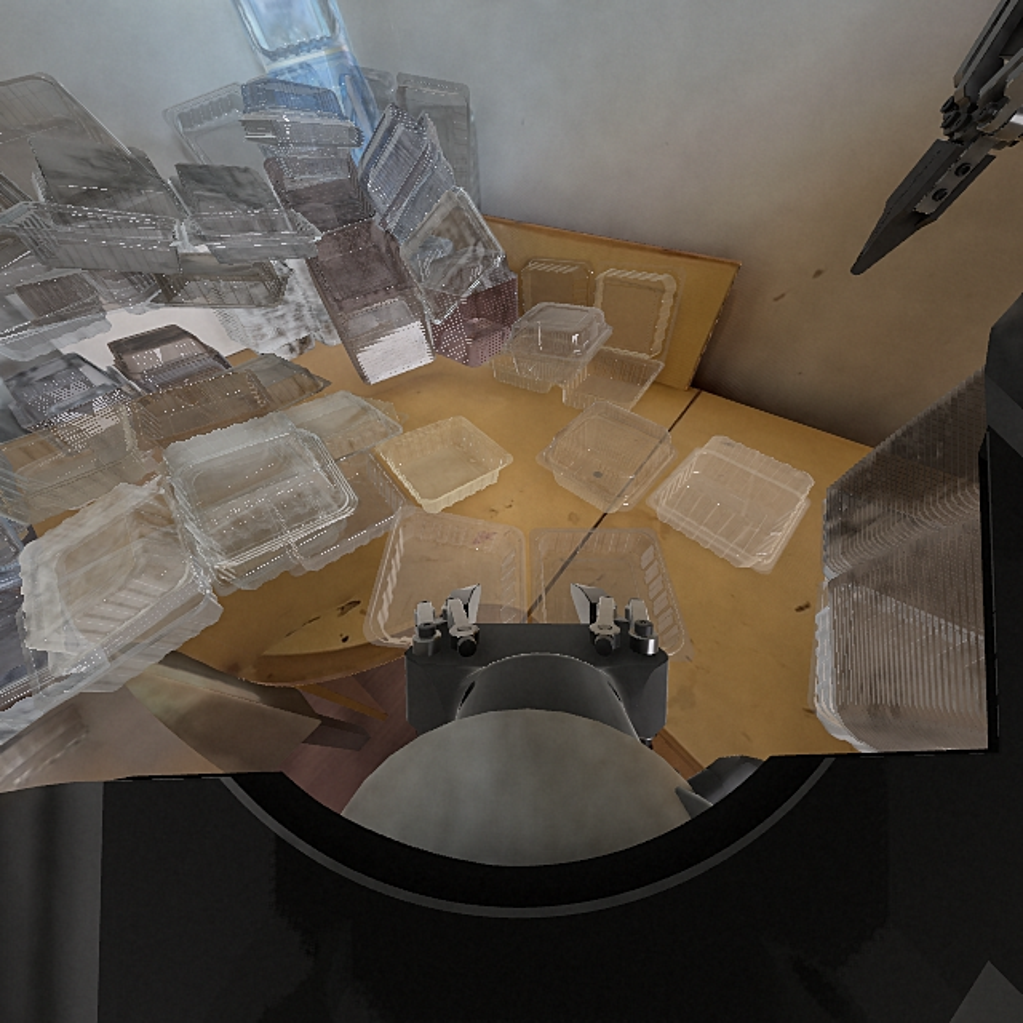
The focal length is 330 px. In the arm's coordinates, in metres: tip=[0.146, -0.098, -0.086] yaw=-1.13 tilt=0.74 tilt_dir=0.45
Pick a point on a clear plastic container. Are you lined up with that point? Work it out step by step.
Clear plastic container: at (750, 512)
Spot straight below the gripper: (525, 594)
Error right in the image ≈ 0.171 m
Error up in the image ≈ 0.052 m
Image right, in the arm's axes = (cos(yaw), sin(yaw)) = (cos(-1.13), sin(-1.13)) = (0.427, -0.904)
Image up, in the arm's axes = (-sin(yaw), cos(yaw)) = (0.904, 0.427)
Move = error right * image right + error up * image up = 0.171 * (0.427, -0.904) + 0.052 * (0.904, 0.427) = (0.120, -0.132) m
New position = tip + move = (0.146, -0.098) + (0.120, -0.132) = (0.266, -0.230) m
Distance to move = sqrt(0.120^2 + (-0.132)^2) = 0.178 m
Lined up (within 0.02 m)? 0.178 >= 0.02, so no
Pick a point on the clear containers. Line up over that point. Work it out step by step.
Clear containers: at (85, 246)
Spot straight below the gripper: (525, 594)
Error right in the image ≈ -0.343 m
Error up in the image ≈ 0.227 m
Image right, in the arm's axes = (cos(yaw), sin(yaw)) = (cos(-1.13), sin(-1.13)) = (0.427, -0.904)
Image up, in the arm's axes = (-sin(yaw), cos(yaw)) = (0.904, 0.427)
Move = error right * image right + error up * image up = -0.343 * (0.427, -0.904) + 0.227 * (0.904, 0.427) = (0.059, 0.407) m
New position = tip + move = (0.146, -0.098) + (0.059, 0.407) = (0.205, 0.309) m
Distance to move = sqrt(0.059^2 + 0.407^2) = 0.411 m
Lined up already (within 0.02 m)? 0.411 >= 0.02, so no
